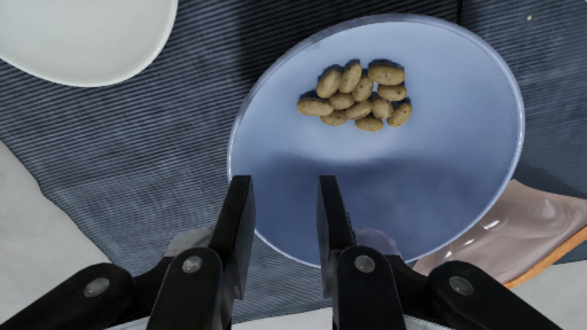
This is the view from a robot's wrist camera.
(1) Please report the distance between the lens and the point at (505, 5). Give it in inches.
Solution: 6.8
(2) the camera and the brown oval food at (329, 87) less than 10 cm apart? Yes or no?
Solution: no
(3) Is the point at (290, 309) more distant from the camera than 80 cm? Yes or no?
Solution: no
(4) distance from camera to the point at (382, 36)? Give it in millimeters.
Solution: 149
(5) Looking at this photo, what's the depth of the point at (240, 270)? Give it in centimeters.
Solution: 7.6
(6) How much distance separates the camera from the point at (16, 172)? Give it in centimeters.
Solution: 23.0
